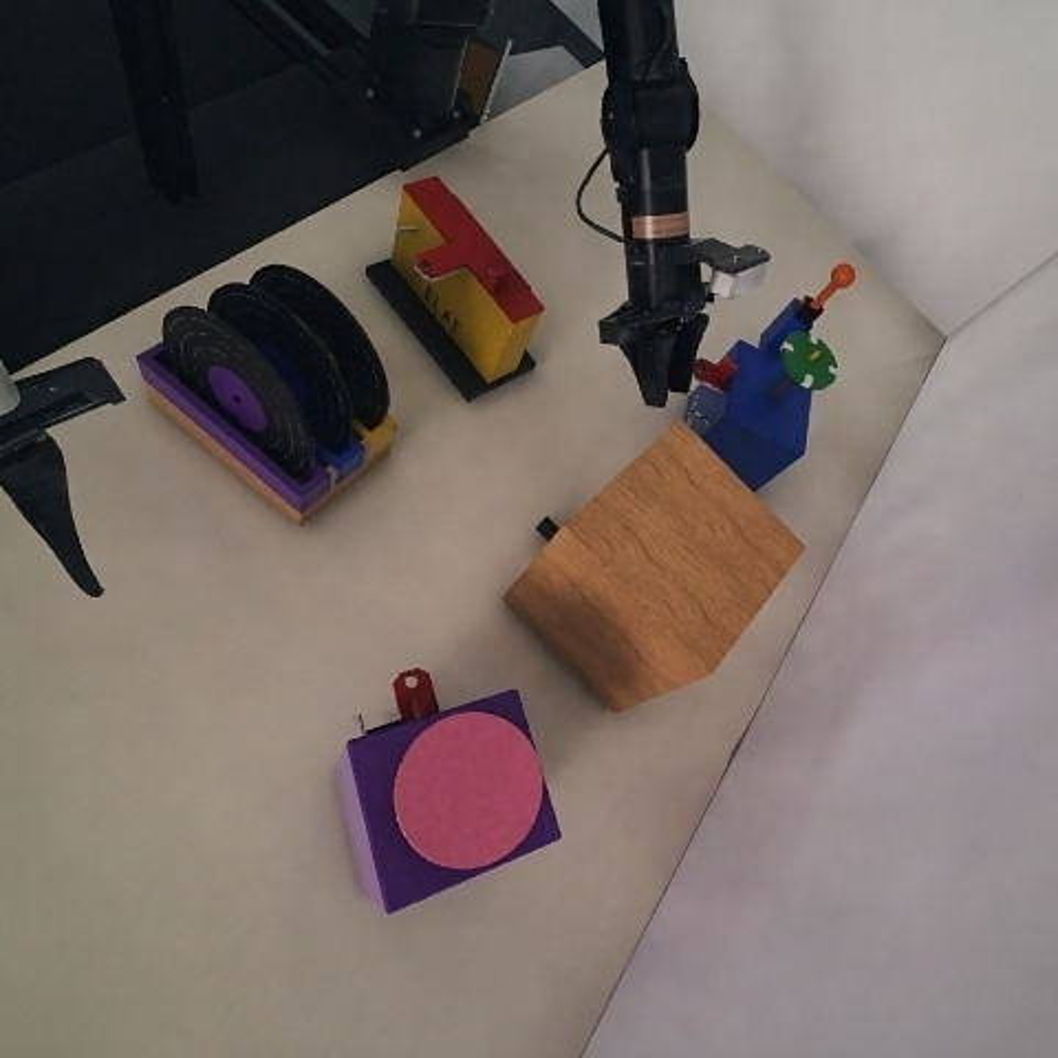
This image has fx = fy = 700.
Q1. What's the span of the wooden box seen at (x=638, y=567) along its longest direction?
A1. approx. 9 inches

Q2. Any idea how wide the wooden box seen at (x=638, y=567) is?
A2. approx. 6 inches

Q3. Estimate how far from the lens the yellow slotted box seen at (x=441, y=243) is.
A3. approx. 26 inches

